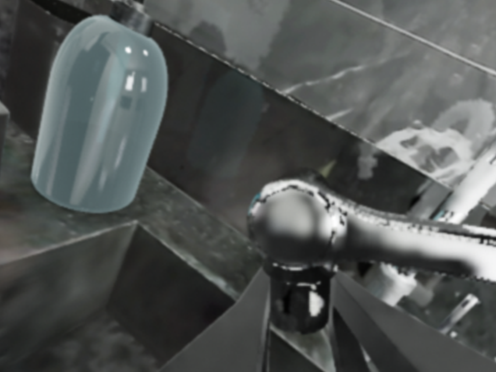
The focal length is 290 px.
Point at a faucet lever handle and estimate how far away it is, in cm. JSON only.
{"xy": [447, 326], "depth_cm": 22.0}
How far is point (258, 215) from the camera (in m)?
0.065
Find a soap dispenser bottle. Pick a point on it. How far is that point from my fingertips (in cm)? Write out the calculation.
Where the fingertips would meet: at (297, 280), depth ≈ 11.0 cm
Soap dispenser bottle: at (119, 116), depth ≈ 19.9 cm
Forward = object depth − fingertip depth = 19.9 − 11.0 = 8.9 cm
Right of the fingertips ≈ -11.5 cm
Down from the fingertips ≈ -8.8 cm
Total distance = √(forward² + right² + down²) = √(8.9² + (-11.5)² + (-8.8)²) = 17.0 cm
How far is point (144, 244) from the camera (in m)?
0.253
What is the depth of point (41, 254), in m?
0.183
